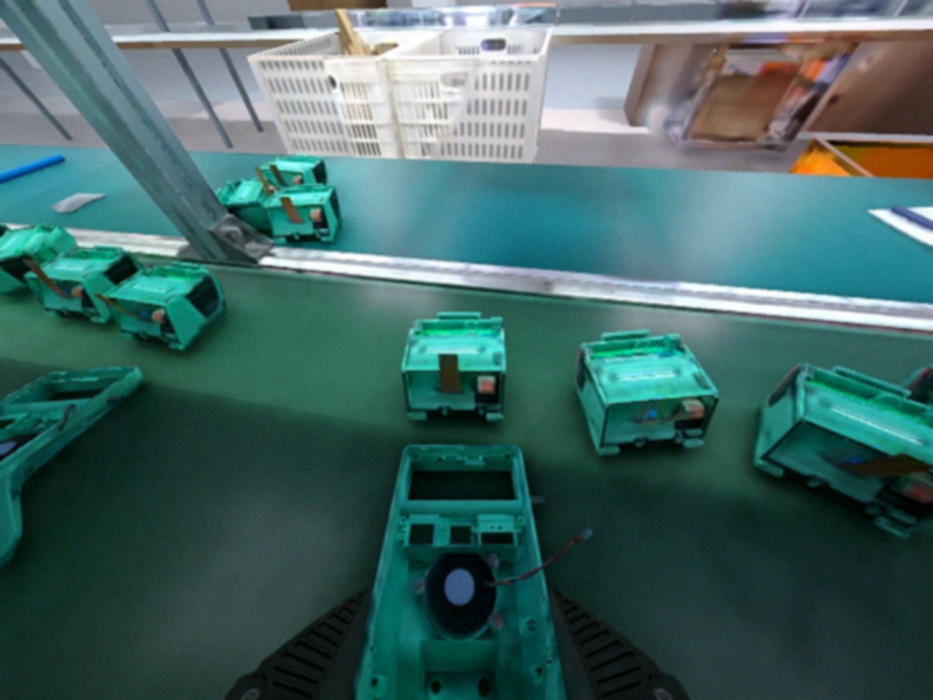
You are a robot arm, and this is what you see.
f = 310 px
Left or right: where is the green module at [675, 407] relative to the jaws?
right
if the hand moves 8 centimetres straight ahead, does it still fall short of the green module at [675, 407]
(Y/N)
N.
On the wrist camera, does the arm need to shift up or down to be pointed dead at the green module at [675, 407]?
up
